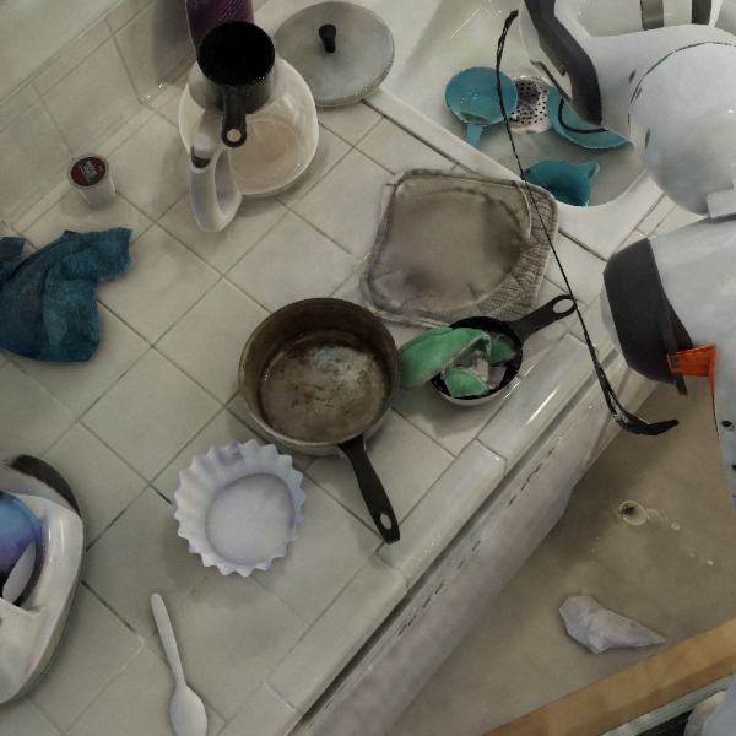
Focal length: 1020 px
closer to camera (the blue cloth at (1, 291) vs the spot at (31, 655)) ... the spot at (31, 655)
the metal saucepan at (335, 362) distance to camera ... 109.2 cm
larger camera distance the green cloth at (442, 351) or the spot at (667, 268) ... the green cloth at (442, 351)
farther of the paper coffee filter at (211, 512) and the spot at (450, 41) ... the spot at (450, 41)
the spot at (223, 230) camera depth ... 117.0 cm
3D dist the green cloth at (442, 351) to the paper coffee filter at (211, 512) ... 28.3 cm
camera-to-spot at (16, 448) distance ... 107.8 cm
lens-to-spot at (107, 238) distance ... 114.3 cm
